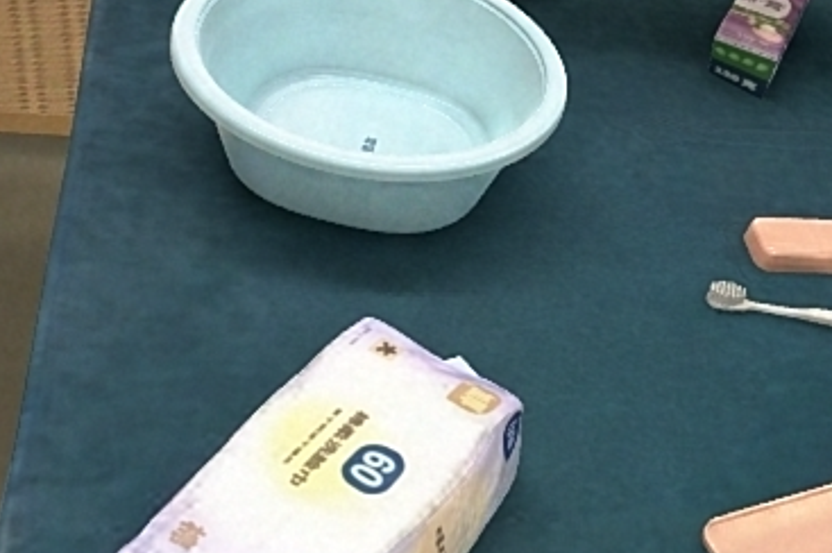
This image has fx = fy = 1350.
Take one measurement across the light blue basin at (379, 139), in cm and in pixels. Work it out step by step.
Physical span ~ 24.7 cm
Edge pixels: (170, 40), (550, 135)
Span in the image = sqrt((550 - 170)**2 + (135 - 40)**2) = 392 px
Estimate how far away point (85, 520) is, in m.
0.696
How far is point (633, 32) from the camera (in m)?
1.149
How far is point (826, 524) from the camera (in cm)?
79.7
